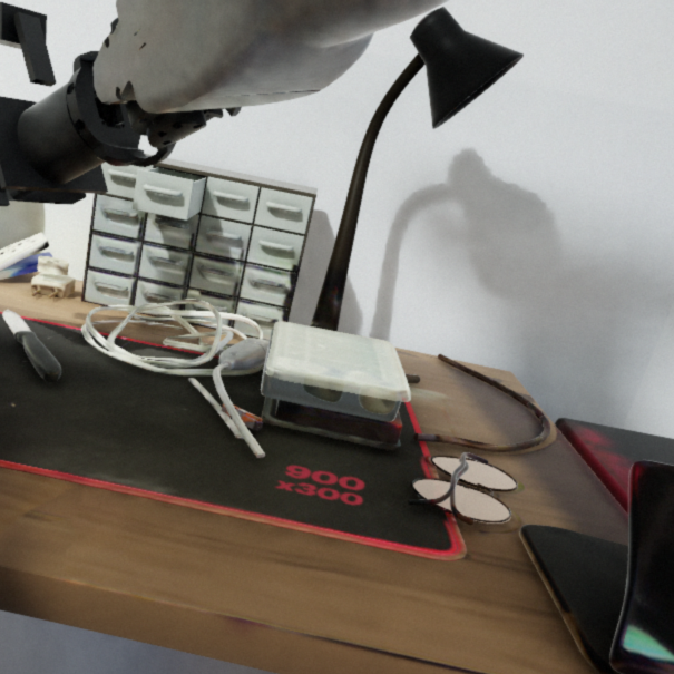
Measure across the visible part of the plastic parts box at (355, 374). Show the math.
Actual size ~ 10.8 cm
Opposite edges: (266, 357), (408, 385)
Size in the image = sqrt((408 - 266)**2 + (385 - 357)**2) = 145 px
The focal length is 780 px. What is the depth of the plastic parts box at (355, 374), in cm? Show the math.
Distance = focal length * actual size / size in the image = 780 * 10.8 / 145 = 58.1 cm
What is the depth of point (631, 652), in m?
0.355
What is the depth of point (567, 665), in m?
0.371
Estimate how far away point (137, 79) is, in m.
0.443
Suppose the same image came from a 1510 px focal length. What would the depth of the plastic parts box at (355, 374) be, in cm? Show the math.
Distance = focal length * actual size / size in the image = 1510 * 10.8 / 145 = 112.5 cm
